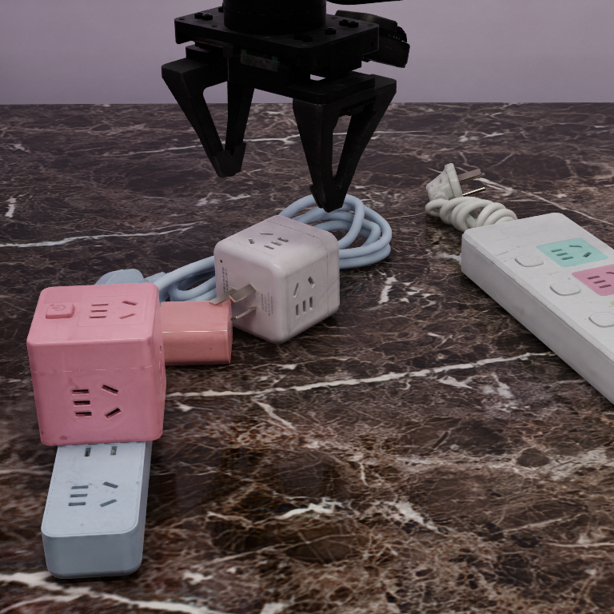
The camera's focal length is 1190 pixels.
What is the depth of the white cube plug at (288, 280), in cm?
74.3
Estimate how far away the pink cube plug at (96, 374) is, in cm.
61.0
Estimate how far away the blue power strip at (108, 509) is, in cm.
55.4
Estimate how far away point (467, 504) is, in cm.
58.6
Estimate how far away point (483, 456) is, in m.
0.62
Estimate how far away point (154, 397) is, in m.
0.58
